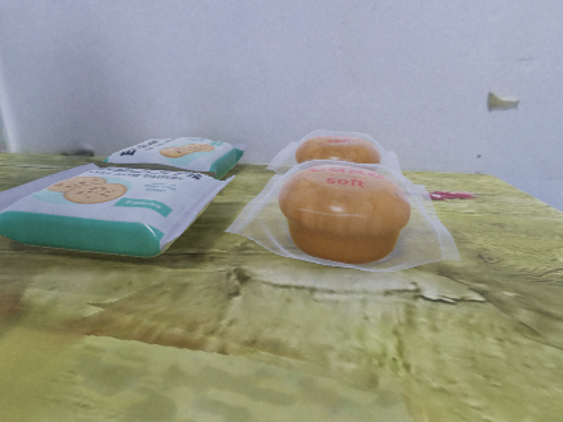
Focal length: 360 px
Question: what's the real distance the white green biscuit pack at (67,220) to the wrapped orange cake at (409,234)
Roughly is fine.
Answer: 15cm.

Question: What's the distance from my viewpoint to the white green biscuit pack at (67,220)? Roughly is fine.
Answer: 16cm.

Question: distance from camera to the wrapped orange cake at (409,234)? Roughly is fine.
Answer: 14cm.

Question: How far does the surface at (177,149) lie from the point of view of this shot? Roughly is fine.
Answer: 27cm.

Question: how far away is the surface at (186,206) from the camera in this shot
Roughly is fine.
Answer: 18cm.

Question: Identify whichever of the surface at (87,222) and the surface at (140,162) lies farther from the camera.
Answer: The surface at (140,162).

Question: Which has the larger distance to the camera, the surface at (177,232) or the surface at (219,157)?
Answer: The surface at (219,157).

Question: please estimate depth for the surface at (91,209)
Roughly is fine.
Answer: 16cm.

